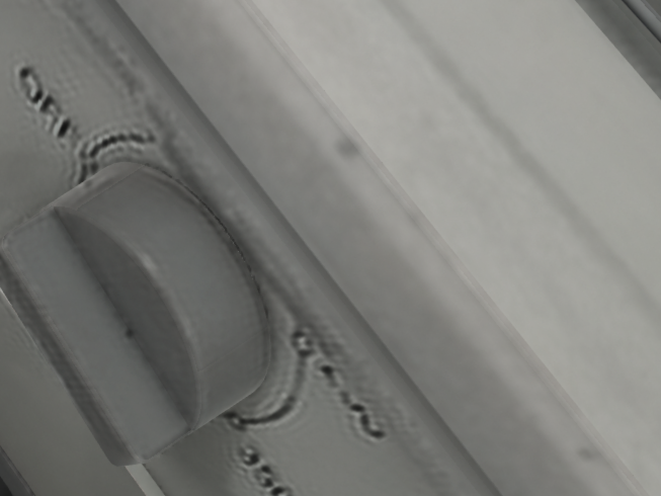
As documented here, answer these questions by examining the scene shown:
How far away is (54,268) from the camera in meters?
0.14

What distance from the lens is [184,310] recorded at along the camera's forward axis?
0.13 meters

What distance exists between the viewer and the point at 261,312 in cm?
13.7

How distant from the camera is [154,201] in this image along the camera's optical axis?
0.13 meters

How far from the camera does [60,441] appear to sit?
0.706 ft

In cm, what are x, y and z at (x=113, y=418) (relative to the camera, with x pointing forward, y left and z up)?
(13.5, 3.1, -2.4)

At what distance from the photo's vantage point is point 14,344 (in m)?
0.21

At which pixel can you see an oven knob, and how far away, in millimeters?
(98, 318), 138 millimeters

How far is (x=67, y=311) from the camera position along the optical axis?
135 mm

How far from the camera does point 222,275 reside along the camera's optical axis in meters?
0.13
